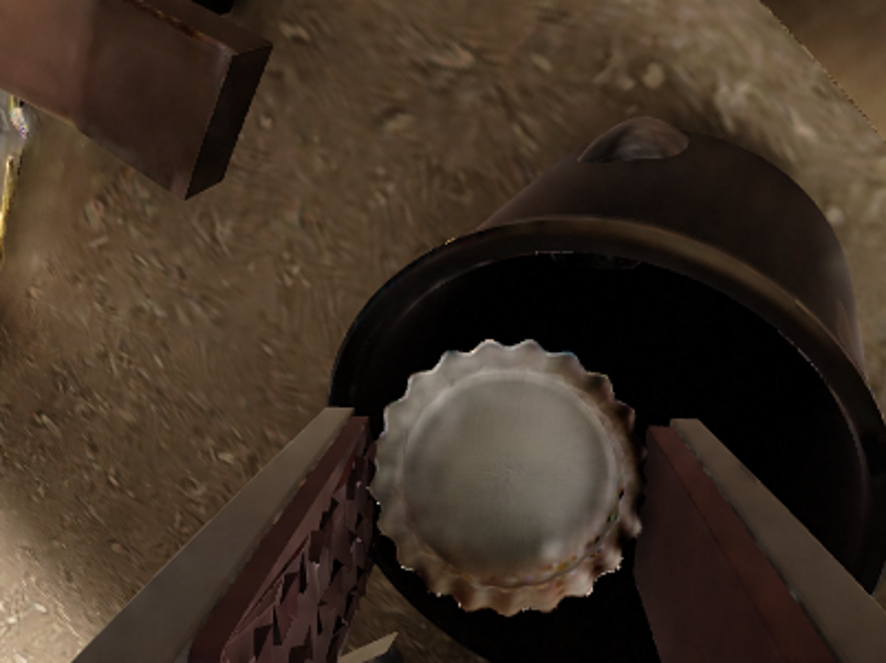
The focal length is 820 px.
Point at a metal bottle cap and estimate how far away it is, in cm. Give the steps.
Position in the image: (563, 501)
Edges: (374, 456), (645, 498)
Size in the image = √((645 − 374)² + (498 − 456)²) = 274 px
Real size ≈ 3.1 cm
Depth = focal length × real size / size in the image = 820 × 3.1 / 274 = 9.3 cm
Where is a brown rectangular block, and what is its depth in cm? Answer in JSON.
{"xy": [168, 87], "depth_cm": 18.1}
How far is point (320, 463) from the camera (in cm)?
7.6
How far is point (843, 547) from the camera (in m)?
0.179
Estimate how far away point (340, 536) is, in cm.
7.7
